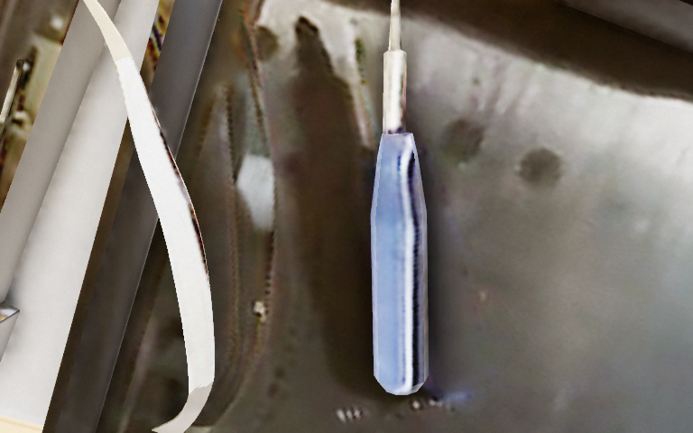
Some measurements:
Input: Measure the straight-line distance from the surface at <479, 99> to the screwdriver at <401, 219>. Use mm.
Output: 35
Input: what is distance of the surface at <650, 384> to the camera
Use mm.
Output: 166
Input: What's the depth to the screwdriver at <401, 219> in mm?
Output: 146
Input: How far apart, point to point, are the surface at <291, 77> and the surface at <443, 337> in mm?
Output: 77
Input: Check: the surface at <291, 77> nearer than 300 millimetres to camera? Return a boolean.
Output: True
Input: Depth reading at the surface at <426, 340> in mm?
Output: 157
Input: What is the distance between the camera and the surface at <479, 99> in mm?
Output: 154
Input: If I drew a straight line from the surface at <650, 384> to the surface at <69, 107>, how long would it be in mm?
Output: 162
